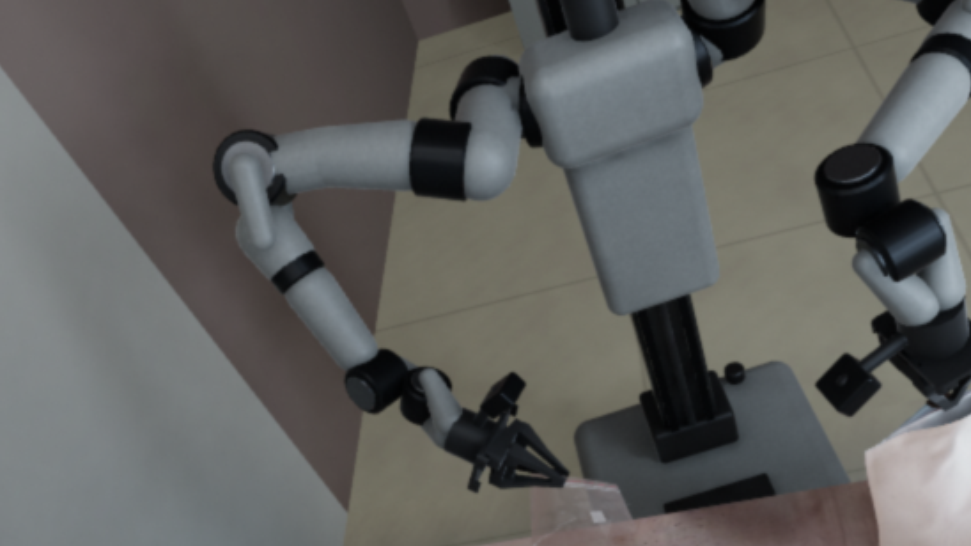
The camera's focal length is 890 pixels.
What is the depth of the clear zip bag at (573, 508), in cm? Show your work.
Actual size: about 11.7 cm
Edges: (531, 516), (623, 500)
Apparent size = sqrt((623 - 531)^2 + (516 - 500)^2) = 93 px
Distance from the camera = focal length * actual size / apparent size = 890 * 11.7 / 93 = 112.0 cm
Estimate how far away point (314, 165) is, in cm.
101.5
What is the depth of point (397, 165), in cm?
99.9
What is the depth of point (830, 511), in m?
1.111
